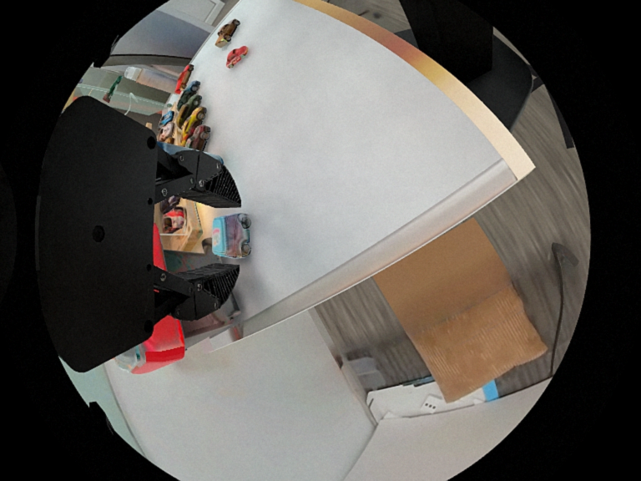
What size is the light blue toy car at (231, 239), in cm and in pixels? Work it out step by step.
True span ≈ 3.9 cm
Edges: (231, 213), (231, 258)
Span in pixels = 258 - 213 = 45 px
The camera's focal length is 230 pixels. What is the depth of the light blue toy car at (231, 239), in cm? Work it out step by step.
Depth = focal length · true span / span in pixels = 230 · 3.9 / 45 = 19.9 cm
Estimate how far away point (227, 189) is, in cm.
15.8
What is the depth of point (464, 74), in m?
0.389
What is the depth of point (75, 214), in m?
0.035
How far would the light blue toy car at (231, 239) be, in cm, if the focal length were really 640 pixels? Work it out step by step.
Depth = focal length · true span / span in pixels = 640 · 3.9 / 45 = 55.5 cm
